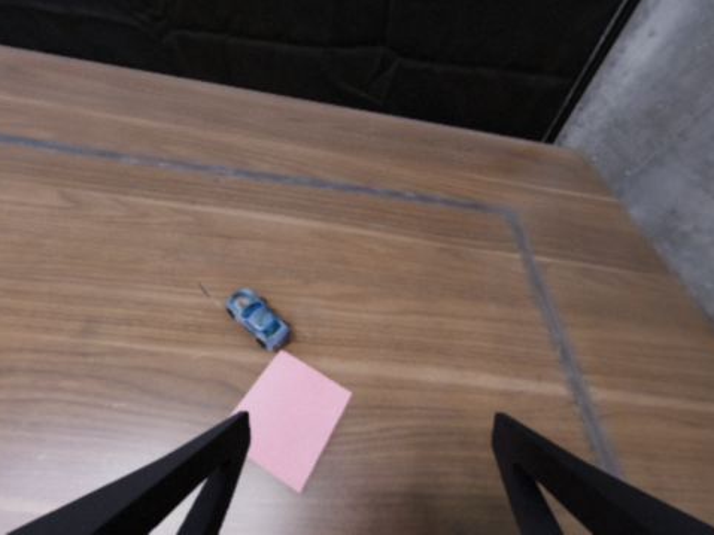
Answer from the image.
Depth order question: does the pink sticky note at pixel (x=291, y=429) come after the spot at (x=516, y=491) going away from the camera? yes
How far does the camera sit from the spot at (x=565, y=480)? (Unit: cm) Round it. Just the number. 6
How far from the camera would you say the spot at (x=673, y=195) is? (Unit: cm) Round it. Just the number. 39
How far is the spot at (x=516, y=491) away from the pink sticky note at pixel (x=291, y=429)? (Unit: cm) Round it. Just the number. 18
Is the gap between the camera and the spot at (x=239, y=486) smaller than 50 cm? yes
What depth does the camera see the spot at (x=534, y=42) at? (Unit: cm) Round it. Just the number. 48
